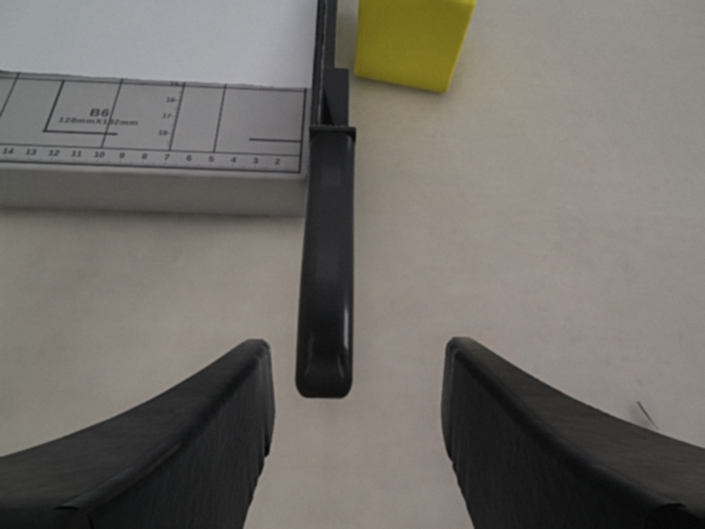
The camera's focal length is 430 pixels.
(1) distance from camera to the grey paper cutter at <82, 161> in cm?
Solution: 19.3
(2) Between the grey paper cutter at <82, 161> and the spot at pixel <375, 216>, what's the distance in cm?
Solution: 14.3
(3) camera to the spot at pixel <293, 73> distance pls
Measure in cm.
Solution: 21.9
